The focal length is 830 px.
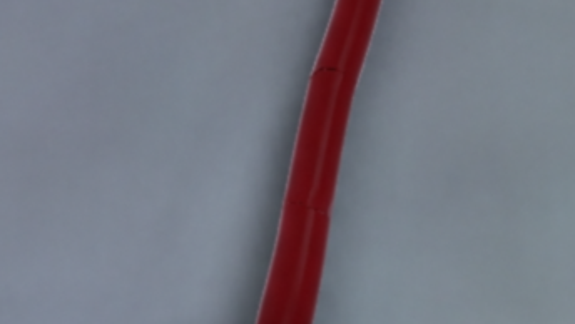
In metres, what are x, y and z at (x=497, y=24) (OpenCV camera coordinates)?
(0.043, -0.028, 0.170)

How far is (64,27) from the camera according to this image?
165mm

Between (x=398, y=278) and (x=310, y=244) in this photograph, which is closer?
(x=310, y=244)

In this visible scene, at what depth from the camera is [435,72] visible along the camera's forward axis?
166 mm

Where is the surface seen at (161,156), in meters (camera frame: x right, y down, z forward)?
(-0.024, -0.001, 0.159)

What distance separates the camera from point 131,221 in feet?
0.513

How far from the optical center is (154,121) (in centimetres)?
16.1

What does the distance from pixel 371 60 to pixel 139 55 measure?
0.046 m

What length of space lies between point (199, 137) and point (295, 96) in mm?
21

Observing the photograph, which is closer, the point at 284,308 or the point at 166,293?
the point at 284,308

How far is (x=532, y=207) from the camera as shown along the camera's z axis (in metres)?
0.161

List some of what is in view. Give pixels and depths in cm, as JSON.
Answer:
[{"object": "stethoscope hose", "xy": [293, 306], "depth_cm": 11.9}]

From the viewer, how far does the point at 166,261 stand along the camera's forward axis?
15.5 centimetres

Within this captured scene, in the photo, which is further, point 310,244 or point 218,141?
point 218,141

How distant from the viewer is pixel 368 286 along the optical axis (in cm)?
15.6

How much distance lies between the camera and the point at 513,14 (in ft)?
0.559

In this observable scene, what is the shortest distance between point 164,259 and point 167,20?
48 millimetres

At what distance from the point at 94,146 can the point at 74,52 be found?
0.78 inches
